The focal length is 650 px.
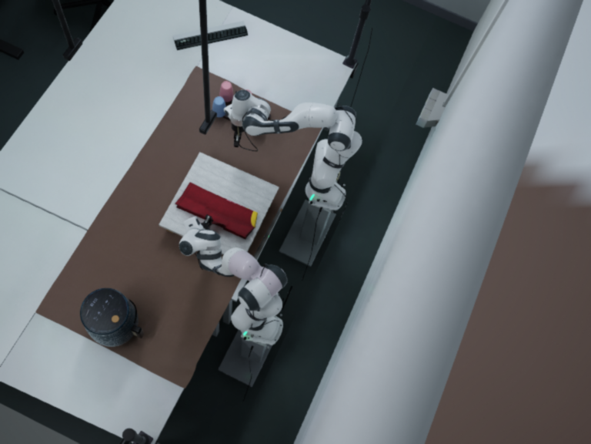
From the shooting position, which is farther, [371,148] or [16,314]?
[371,148]

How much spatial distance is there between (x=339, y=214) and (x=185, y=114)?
1258 millimetres

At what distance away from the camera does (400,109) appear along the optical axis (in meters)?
4.593

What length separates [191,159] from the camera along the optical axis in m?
3.456

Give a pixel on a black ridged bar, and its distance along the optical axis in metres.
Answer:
(216,33), 3.742 metres

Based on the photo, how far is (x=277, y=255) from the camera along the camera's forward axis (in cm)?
409.9

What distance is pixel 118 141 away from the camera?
11.302 feet

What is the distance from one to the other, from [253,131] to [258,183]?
0.451 metres

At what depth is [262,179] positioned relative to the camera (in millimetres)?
3456

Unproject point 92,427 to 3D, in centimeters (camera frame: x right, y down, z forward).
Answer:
(-113.5, 114.8, 361.8)

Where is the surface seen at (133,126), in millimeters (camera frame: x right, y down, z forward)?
(-874, -517, 3488)

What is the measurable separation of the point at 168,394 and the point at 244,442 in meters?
0.856

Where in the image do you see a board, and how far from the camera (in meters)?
[255,193], 3.304 meters

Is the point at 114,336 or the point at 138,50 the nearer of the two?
the point at 114,336

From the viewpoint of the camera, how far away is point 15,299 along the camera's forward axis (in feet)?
10.151

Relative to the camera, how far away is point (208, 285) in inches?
126.51

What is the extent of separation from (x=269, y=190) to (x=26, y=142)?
1302 mm

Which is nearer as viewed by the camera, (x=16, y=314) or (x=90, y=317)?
(x=90, y=317)

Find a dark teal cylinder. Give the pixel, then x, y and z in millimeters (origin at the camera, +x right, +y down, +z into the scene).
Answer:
(111,307), at (-812, 376, 2860)

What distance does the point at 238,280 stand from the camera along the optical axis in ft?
10.622
